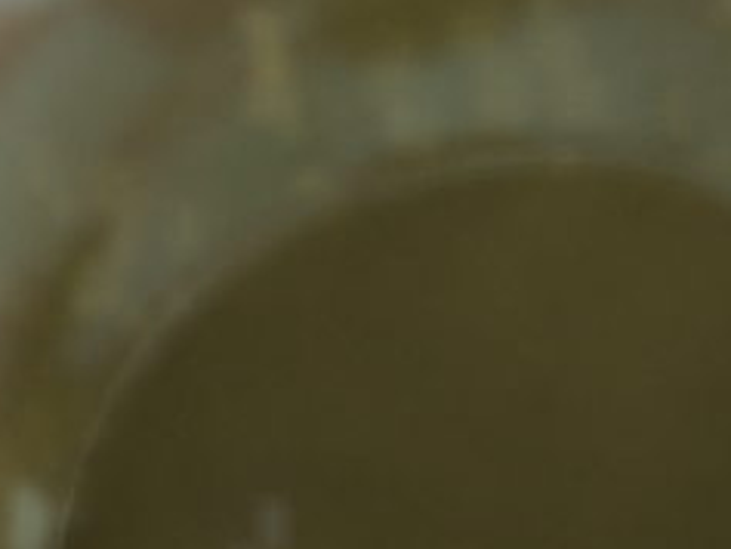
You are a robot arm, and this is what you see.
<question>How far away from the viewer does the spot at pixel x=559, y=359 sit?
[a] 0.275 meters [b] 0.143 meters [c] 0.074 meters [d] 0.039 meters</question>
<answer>b</answer>
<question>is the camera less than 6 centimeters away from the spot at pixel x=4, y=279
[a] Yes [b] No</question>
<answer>b</answer>
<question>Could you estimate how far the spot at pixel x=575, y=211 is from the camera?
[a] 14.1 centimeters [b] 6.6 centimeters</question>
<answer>a</answer>
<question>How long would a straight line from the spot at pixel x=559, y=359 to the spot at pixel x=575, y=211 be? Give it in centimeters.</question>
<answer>1.0 centimeters.</answer>
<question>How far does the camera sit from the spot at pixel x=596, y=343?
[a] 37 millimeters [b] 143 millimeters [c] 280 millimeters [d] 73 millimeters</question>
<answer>b</answer>
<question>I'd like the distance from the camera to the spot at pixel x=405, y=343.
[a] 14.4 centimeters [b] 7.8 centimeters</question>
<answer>a</answer>
